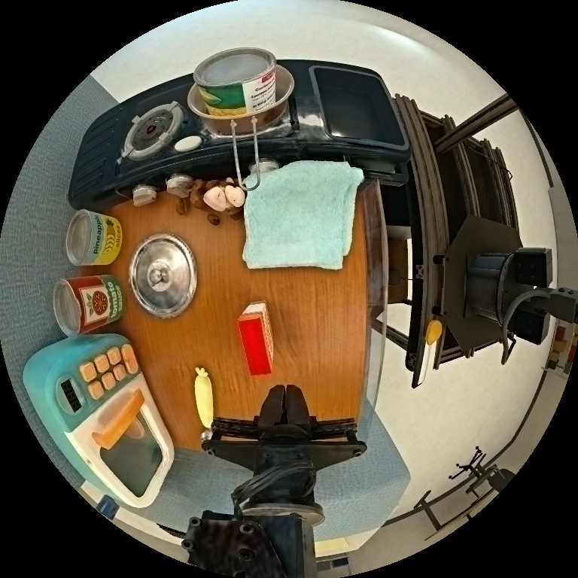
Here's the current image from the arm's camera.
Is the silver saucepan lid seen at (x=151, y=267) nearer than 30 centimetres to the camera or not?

Yes.

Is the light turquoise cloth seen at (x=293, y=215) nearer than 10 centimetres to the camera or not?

No.

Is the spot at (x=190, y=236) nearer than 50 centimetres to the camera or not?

Yes.

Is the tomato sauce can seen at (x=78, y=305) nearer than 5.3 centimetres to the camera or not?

No.

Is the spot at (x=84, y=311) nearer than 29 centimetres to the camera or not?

Yes.

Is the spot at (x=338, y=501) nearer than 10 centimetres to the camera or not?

No.

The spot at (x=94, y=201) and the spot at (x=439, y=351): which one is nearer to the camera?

The spot at (x=94, y=201).

